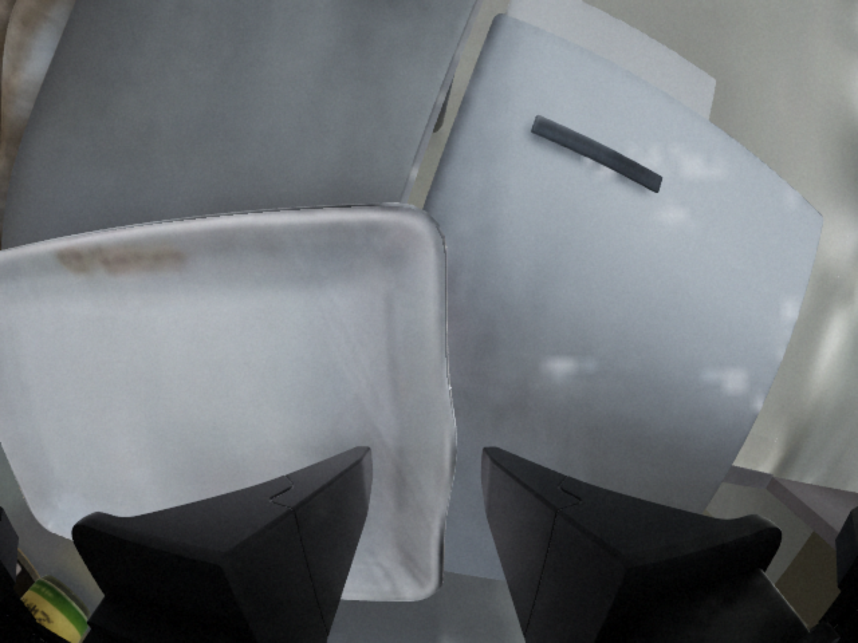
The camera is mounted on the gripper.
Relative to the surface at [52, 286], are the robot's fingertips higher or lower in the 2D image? Lower
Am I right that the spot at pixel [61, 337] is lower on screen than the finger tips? No
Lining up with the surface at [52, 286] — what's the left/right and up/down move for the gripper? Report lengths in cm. Left: 13.7 centimetres / up: 5.1 centimetres
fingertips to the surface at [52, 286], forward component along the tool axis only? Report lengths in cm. 0.7 centimetres
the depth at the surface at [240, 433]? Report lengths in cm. 12.0 centimetres
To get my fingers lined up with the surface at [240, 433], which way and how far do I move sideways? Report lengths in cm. Left: 6.0 centimetres
